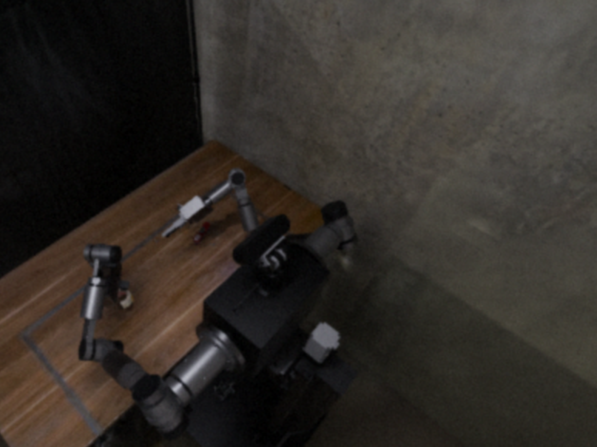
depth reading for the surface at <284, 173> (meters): 1.9
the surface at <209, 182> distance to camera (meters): 1.8
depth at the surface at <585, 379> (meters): 1.6
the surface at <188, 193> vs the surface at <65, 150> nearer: surface at <65, 150>
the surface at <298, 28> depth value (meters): 1.5
